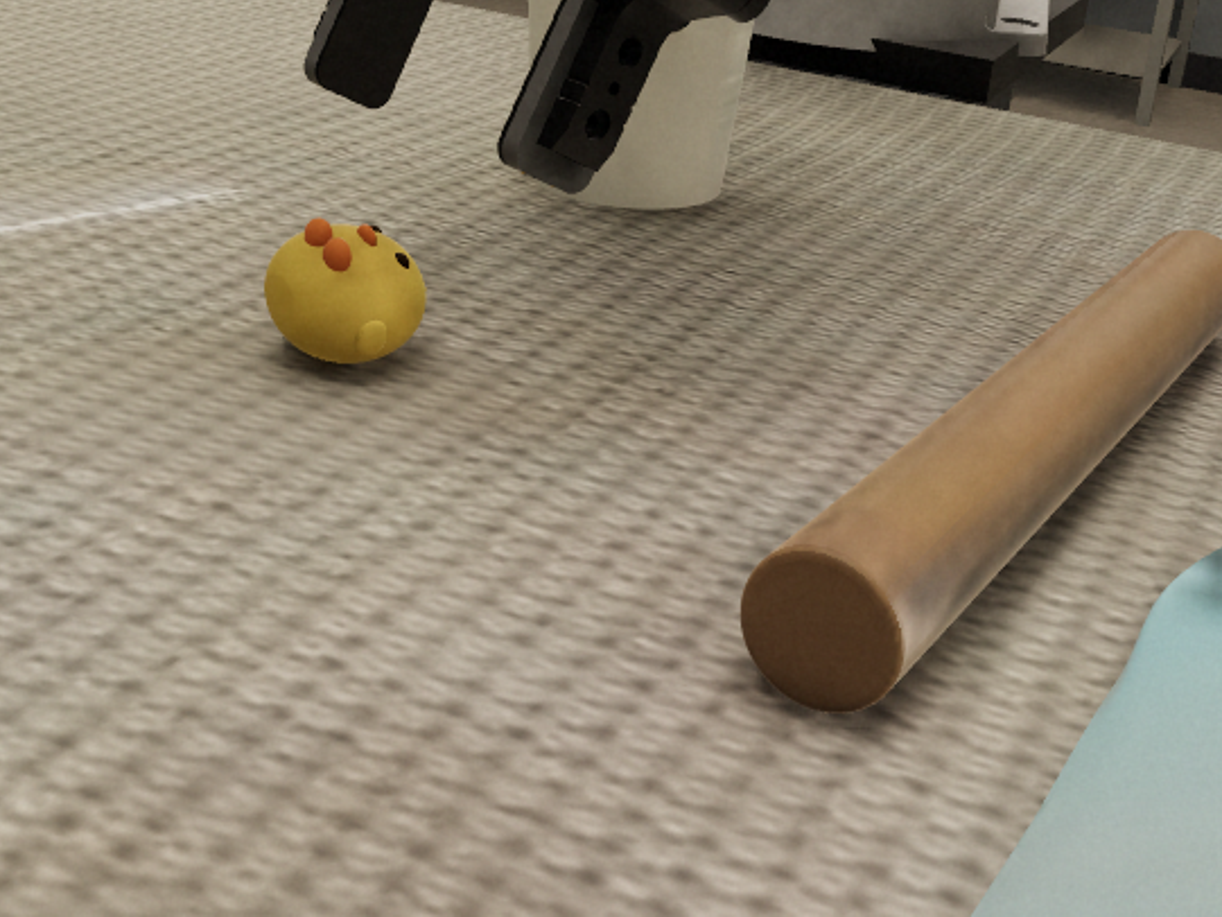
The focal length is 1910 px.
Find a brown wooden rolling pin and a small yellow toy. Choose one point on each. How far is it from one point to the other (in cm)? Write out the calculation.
Brown wooden rolling pin: pixel (915, 540), depth ≈ 31.5 cm
Small yellow toy: pixel (358, 301), depth ≈ 41.4 cm
Offset across the image ≈ 11.1 cm
Depth offset = 41.4 - 31.5 = 9.9 cm
Straight-line distance = √(offset across the image² + depth offset²) = √(11.1² + 9.9²) = 14.9 cm
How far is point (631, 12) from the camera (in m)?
0.382
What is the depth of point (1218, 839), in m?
0.273
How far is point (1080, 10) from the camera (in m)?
0.910
